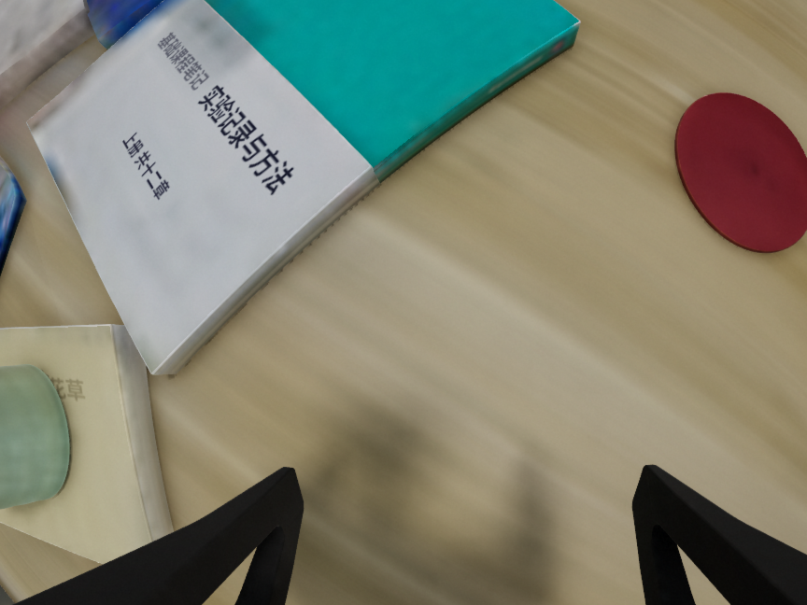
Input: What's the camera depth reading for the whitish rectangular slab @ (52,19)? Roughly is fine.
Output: 20 cm.
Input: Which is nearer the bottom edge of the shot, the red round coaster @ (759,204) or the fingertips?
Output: The fingertips.
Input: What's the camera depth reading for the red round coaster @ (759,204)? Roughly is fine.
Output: 20 cm.
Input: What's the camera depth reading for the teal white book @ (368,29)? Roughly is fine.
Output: 19 cm.
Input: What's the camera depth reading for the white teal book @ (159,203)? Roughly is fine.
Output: 20 cm.
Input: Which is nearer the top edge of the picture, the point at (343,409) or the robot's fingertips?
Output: The point at (343,409).
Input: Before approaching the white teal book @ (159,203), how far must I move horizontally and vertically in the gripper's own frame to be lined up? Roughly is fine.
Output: Left 15 cm / up 5 cm.
